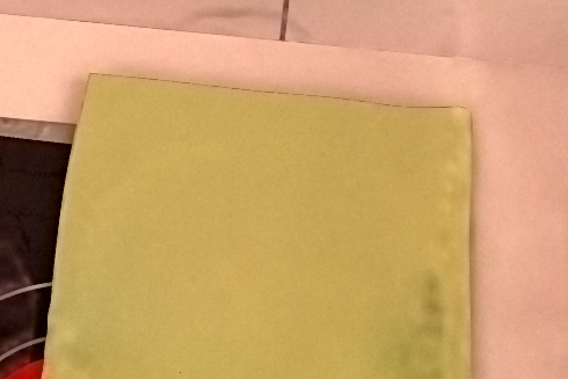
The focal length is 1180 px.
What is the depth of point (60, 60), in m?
0.344
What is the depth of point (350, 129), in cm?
32.3
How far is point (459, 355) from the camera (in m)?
0.296
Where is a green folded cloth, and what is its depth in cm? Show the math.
Pixel: (190, 209)
Opposite edges: (54, 263), (470, 301)
Size in pixels = sqrt((470 - 54)^2 + (301 - 263)^2) = 418 px
True size ≈ 10.7 cm
Depth = focal length * true size / size in pixels = 1180 * 10.7 / 418 = 30.2 cm
